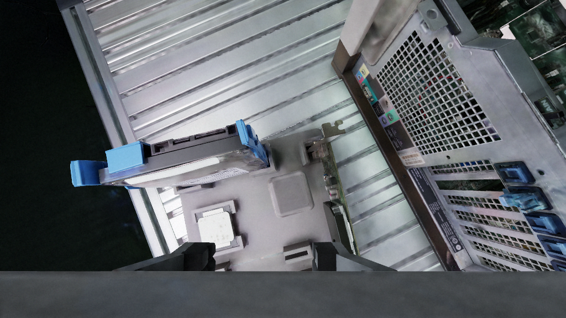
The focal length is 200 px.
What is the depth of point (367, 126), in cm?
29.7
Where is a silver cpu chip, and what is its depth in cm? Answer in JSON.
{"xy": [211, 229], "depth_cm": 26.3}
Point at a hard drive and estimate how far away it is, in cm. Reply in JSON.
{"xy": [174, 169], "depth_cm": 13.6}
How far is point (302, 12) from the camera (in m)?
0.322
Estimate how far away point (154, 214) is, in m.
0.299
